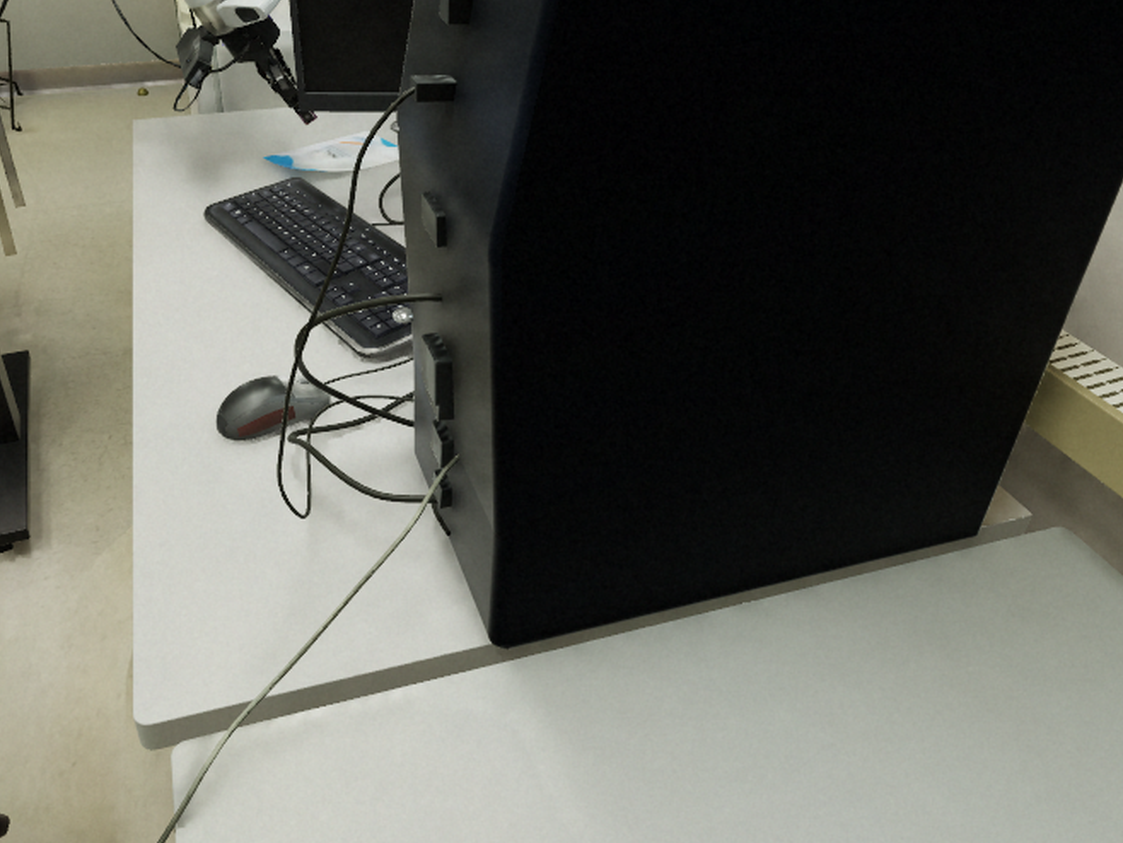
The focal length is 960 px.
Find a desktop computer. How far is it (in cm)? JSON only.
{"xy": [782, 120], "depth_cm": 53.7}
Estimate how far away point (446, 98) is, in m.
0.59
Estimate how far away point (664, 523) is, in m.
0.69
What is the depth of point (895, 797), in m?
0.62
